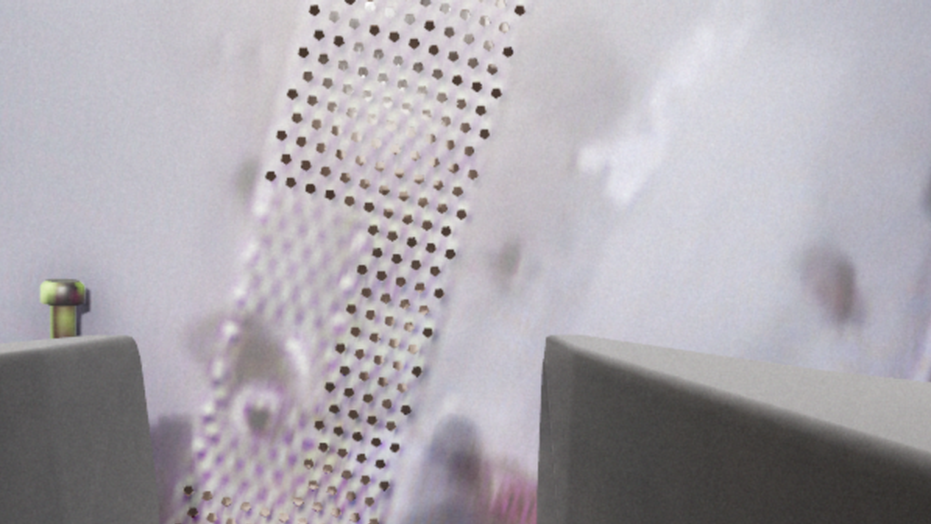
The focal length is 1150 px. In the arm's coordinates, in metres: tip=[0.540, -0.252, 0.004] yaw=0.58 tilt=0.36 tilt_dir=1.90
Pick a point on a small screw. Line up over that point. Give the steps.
Small screw: pixel (52, 292)
Spot straight below the gripper: (341, 360)
Offset right in the image ≈ -0.028 m
Offset up in the image ≈ 0.009 m
Image right, in the arm's axes = (cos(yaw), sin(yaw)) = (cos(0.58), sin(0.58)) = (0.836, 0.548)
Image up, in the arm's axes = (-sin(yaw), cos(yaw)) = (-0.548, 0.836)
Move = offset right × image right + offset up × image up = -0.028 × (0.836, 0.548) + 0.009 × (-0.548, 0.836) = (-0.028, -0.008) m
New position = tip + move = (0.540, -0.252) + (-0.028, -0.008) = (0.512, -0.260) m
Distance to move = √((-0.028)² + (-0.008)²) = 0.029 m
Lined up already (within 0.02 m)? 0.029 ≥ 0.02, so no
